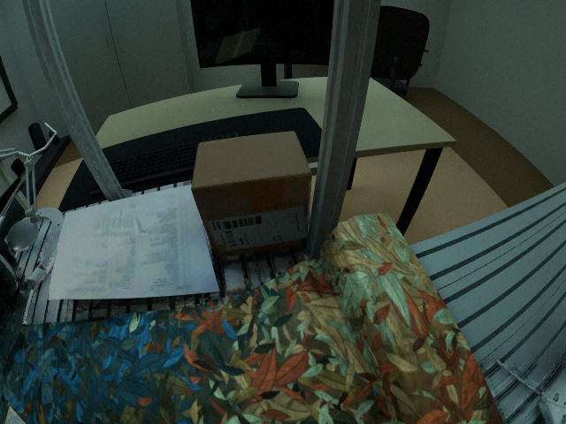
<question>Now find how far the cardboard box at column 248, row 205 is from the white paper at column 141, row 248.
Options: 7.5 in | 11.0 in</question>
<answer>7.5 in</answer>
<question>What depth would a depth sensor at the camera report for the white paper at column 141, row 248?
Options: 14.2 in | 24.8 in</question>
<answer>14.2 in</answer>
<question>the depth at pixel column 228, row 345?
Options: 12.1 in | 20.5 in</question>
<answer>12.1 in</answer>
